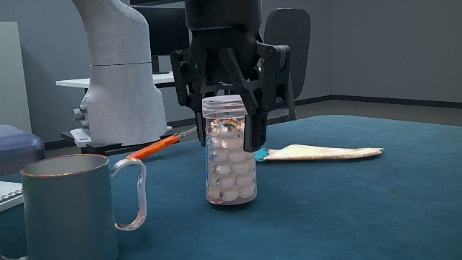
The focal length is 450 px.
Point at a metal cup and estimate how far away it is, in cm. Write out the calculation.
Position in the image: (71, 183)
Endpoints: (24, 206), (146, 206)
Span in pixels = 146 − 24 = 122 px
Actual span ≈ 9.2 cm
Distance from the camera = focal length × actual span ÷ span in pixels = 450 × 9.2 ÷ 122 = 33.9 cm
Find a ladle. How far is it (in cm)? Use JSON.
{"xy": [136, 154], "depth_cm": 65.9}
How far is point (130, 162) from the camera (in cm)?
35.7
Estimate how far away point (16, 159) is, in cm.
75.9
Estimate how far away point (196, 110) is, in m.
0.468
